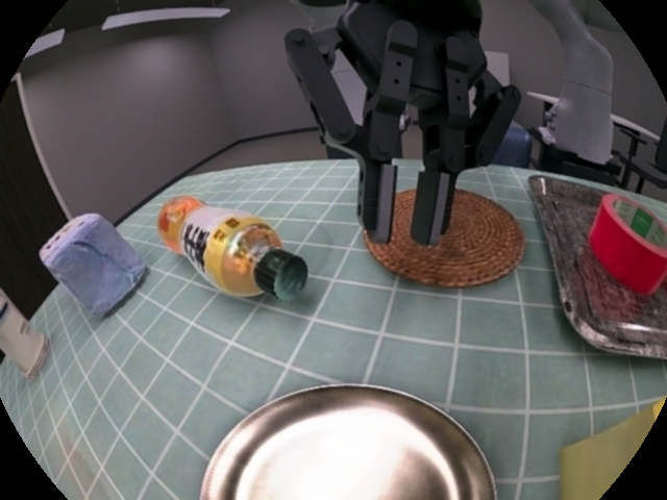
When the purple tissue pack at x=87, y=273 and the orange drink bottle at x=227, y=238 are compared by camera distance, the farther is the purple tissue pack.
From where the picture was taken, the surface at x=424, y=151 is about 5 inches away.
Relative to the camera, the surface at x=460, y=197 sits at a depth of 10 inches.
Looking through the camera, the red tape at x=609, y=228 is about 5 inches away.
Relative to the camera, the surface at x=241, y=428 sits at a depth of 4 inches.
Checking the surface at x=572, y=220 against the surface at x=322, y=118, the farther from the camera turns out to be the surface at x=572, y=220.
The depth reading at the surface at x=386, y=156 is 4 inches.
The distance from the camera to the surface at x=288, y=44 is 3 inches.
